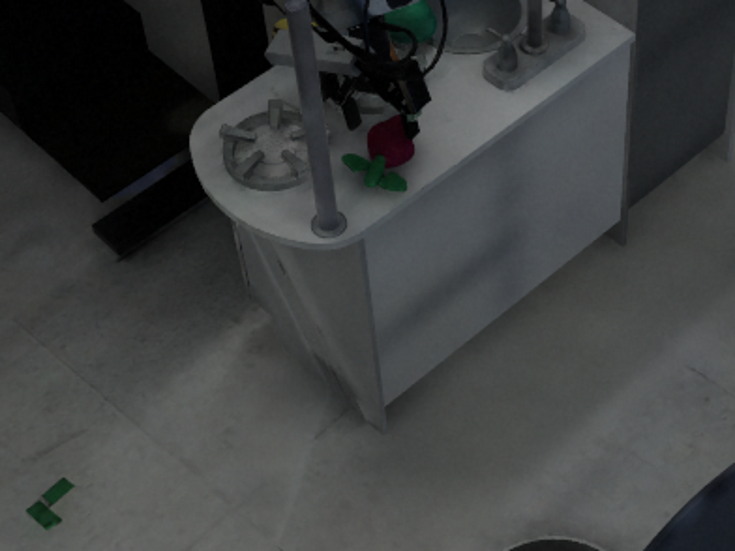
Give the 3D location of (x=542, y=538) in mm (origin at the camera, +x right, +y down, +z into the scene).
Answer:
(237, 356, 2221)

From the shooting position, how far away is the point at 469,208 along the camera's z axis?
7.083 ft

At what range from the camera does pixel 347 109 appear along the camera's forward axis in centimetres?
206.5

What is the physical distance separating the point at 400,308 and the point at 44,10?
3.159 feet

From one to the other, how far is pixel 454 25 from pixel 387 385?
0.51m

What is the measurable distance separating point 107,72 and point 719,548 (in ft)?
5.56

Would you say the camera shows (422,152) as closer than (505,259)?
Yes

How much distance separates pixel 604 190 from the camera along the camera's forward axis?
239.5cm

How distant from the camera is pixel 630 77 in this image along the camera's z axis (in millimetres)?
2253

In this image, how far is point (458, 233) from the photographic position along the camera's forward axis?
7.134ft

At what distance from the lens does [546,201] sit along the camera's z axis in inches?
90.25

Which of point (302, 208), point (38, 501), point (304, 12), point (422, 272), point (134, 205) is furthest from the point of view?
point (134, 205)

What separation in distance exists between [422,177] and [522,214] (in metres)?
0.26

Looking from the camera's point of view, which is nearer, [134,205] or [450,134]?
[450,134]

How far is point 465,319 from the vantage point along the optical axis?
7.624 ft

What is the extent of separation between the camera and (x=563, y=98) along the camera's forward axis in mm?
2165

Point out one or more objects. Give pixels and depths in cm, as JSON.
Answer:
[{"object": "plush beet", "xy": [390, 132], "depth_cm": 203.8}]

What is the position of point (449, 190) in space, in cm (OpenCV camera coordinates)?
(10.4, -10.9, 209.7)
